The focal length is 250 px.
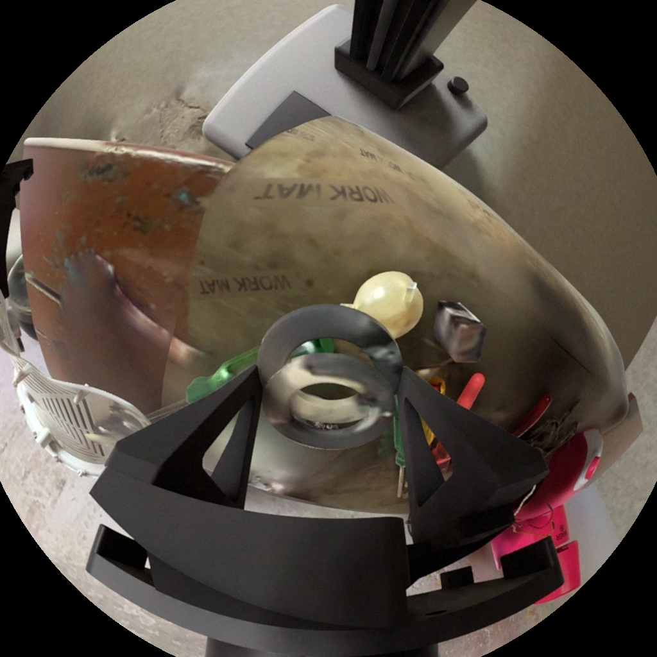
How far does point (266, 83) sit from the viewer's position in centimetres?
31.2

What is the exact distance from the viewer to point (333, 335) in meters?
0.100

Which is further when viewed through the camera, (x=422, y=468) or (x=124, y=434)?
(x=124, y=434)

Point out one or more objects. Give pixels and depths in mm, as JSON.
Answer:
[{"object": "small rectangular block", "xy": [463, 335], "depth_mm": 124}, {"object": "grey flat ring", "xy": [281, 403], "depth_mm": 115}, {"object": "red handled pliers", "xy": [536, 416], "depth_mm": 198}]

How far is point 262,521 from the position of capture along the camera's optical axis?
0.034 m

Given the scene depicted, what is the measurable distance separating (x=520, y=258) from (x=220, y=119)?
56.7 cm

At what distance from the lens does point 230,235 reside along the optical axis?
0.140 metres

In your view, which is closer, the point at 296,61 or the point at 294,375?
the point at 294,375

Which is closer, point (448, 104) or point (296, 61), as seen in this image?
point (296, 61)

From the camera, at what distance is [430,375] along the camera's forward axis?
0.613 ft

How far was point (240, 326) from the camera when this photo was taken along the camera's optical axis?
6.68 inches

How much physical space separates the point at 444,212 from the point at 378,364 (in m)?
0.141

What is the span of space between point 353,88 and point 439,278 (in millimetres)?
462

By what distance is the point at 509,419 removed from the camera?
21.9 cm

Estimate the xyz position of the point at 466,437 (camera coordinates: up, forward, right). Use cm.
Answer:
(-2.8, 5.4, 3.6)

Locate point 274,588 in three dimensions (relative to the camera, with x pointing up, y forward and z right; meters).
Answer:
(-0.042, 0.024, -0.009)

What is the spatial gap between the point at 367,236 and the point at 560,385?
283mm

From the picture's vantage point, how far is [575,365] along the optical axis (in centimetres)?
18.7
